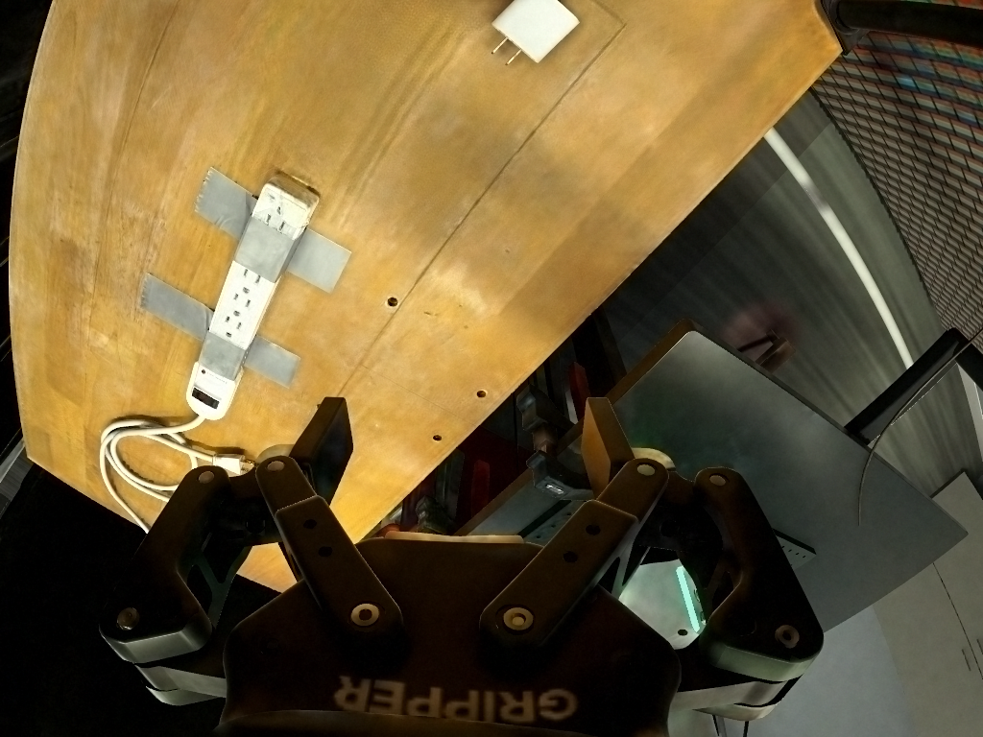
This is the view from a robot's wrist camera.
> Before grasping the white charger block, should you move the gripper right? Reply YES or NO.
YES
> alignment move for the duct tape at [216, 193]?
left: 0.226 m and up: 0.074 m
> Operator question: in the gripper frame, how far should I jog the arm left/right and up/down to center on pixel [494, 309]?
right: 0.011 m and down: 0.047 m
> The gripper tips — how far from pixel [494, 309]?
0.264 m
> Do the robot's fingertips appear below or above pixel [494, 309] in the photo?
below
